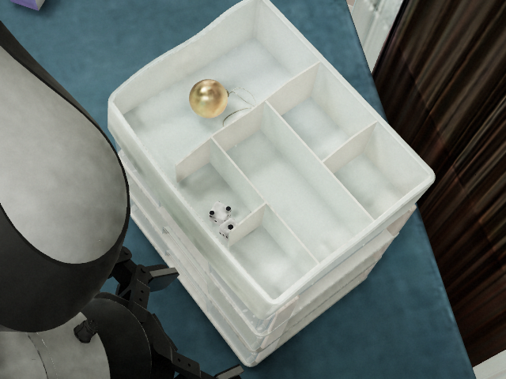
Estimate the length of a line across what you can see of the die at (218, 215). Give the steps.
Physical size ≈ 1.7 cm
Endpoints: (214, 223), (225, 204)
Size in the image = √((225 − 214)² + (223 − 204)²) = 22 px
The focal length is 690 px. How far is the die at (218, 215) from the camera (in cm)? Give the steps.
Depth = focal length × physical size ÷ size in the image = 690 × 1.7 ÷ 22 = 53.3 cm
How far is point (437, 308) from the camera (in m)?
0.71
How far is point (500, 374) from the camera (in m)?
1.08
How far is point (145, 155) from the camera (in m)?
0.52
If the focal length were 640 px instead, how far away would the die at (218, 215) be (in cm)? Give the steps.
Depth = focal length × physical size ÷ size in the image = 640 × 1.7 ÷ 22 = 49.5 cm
